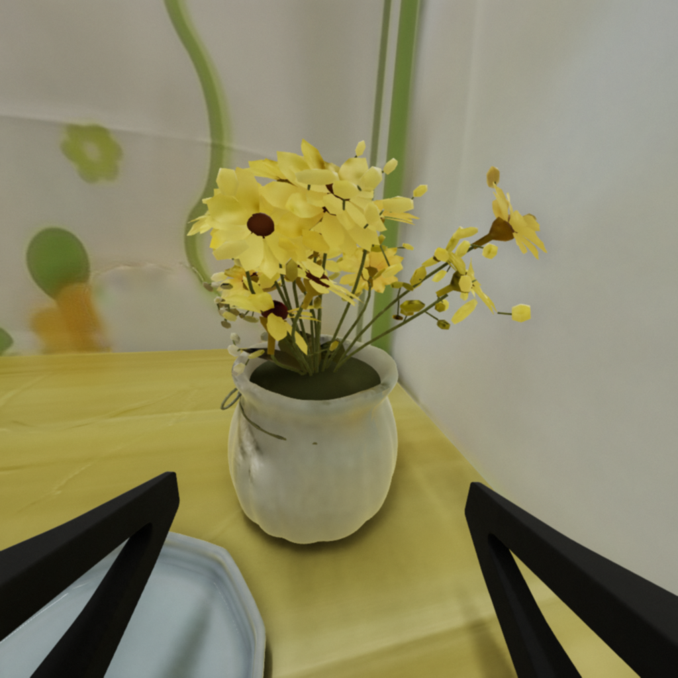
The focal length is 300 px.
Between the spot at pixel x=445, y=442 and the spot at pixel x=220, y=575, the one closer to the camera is the spot at pixel x=220, y=575.
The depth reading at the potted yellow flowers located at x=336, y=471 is thirteen centimetres.
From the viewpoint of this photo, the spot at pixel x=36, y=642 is ten centimetres away.
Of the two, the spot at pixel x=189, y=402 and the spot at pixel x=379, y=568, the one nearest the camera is the spot at pixel x=379, y=568.
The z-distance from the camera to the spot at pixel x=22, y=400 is twenty-five centimetres.
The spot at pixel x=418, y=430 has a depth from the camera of twenty-three centimetres.
